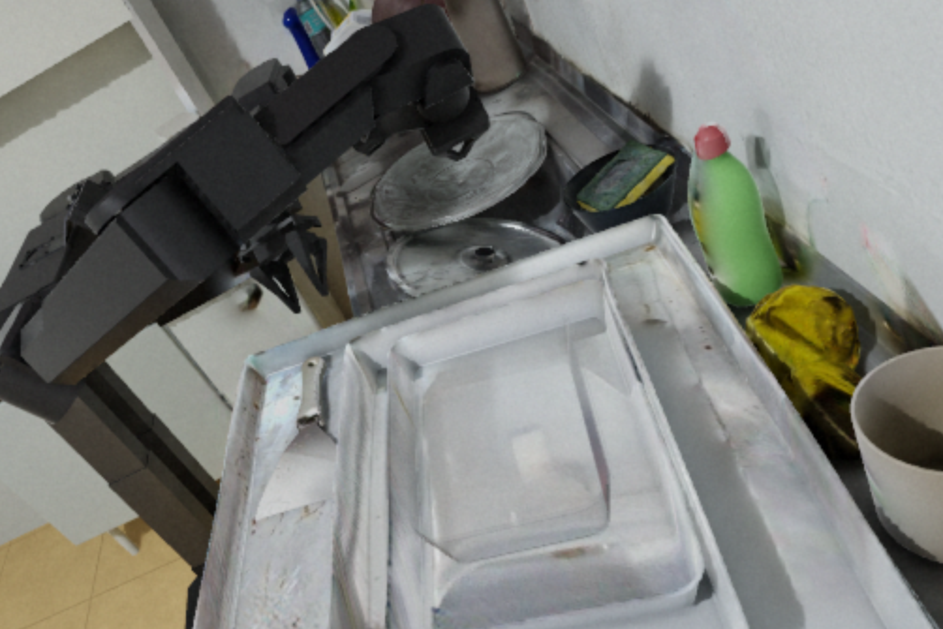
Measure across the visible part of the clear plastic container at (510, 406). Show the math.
Real span ~ 18.2 cm
Edges: (403, 459), (599, 416)
Span in the image = sqrt((599 - 403)**2 + (459 - 416)**2) = 201 px
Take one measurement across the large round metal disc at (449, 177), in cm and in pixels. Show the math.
Real span ~ 31.9 cm
Edges: (370, 208), (546, 141)
Span in the image = sqrt((546 - 370)**2 + (208 - 141)**2) = 188 px
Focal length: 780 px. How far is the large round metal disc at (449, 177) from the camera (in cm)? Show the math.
Depth = focal length * real span / span in the image = 780 * 31.9 / 188 = 132.4 cm
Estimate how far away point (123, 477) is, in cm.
126.6
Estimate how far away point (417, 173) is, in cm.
143.5
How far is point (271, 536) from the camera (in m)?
0.833
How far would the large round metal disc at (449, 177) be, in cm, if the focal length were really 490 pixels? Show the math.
Depth = focal length * real span / span in the image = 490 * 31.9 / 188 = 83.1 cm
